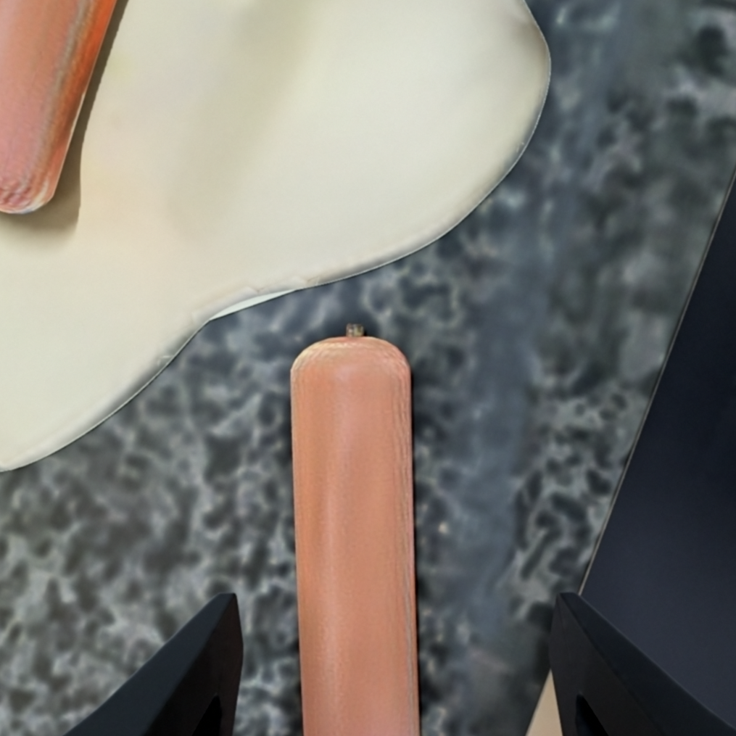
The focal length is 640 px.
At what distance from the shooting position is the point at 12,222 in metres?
0.14

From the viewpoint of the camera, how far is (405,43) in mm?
132

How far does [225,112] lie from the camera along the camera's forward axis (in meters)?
0.13

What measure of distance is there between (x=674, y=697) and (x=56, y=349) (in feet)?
0.42

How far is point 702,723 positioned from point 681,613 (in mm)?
773

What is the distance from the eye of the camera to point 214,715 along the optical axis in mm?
93

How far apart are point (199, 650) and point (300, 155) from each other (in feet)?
0.31

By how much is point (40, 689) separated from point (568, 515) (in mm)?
124

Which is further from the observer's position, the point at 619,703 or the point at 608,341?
the point at 608,341

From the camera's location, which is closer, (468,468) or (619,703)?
(619,703)

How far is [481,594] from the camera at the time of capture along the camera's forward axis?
0.14 metres

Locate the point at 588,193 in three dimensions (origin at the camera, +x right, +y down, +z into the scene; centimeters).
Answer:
(4.6, -3.7, 13.5)

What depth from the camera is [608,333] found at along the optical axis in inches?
5.36

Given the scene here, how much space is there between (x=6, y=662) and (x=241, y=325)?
0.302 feet

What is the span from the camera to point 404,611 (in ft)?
0.43

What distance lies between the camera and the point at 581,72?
13.4 cm

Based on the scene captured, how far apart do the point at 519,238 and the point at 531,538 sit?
0.212ft

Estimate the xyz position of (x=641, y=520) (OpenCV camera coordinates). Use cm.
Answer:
(31.1, 17.3, 72.1)

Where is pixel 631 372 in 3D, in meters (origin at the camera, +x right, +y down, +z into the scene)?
(0.057, 0.001, 0.136)

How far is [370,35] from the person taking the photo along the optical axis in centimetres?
13.2
